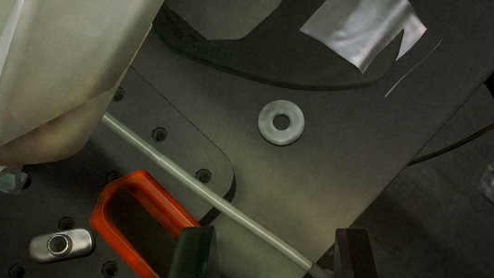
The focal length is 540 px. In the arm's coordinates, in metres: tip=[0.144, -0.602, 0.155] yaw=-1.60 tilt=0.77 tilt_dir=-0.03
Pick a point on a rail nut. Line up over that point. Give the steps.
Rail nut: at (75, 243)
Spot straight below the gripper: (281, 275)
Error right in the picture ≈ -0.079 m
Error up in the picture ≈ 0.012 m
Picture right, in the arm's axes = (cos(yaw), sin(yaw)) = (cos(-1.60), sin(-1.60)) = (-0.029, -1.000)
Picture up, in the arm's axes = (-sin(yaw), cos(yaw)) = (1.000, -0.029)
Move = error right × picture right + error up × picture up = -0.079 × (-0.029, -1.000) + 0.012 × (1.000, -0.029) = (0.014, 0.079) m
Goal = tip + move = (0.144, -0.602) + (0.014, 0.079) = (0.158, -0.523) m
Length of the move = √(0.014² + 0.079²) = 0.080 m
Lined up already (within 0.02 m)? 0.080 ≥ 0.02, so no
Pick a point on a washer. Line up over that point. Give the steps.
Washer: at (292, 129)
Spot straight below the gripper: (281, 275)
Error right in the picture ≈ 0.005 m
Error up in the picture ≈ 0.061 m
Picture right, in the arm's axes = (cos(yaw), sin(yaw)) = (cos(-1.60), sin(-1.60)) = (-0.029, -1.000)
Picture up, in the arm's axes = (-sin(yaw), cos(yaw)) = (1.000, -0.029)
Move = error right × picture right + error up × picture up = 0.005 × (-0.029, -1.000) + 0.061 × (1.000, -0.029) = (0.061, -0.007) m
Goal = tip + move = (0.144, -0.602) + (0.061, -0.007) = (0.205, -0.609) m
Length of the move = √(0.061² + (-0.007)²) = 0.061 m
Lined up already (within 0.02 m)? 0.061 ≥ 0.02, so no
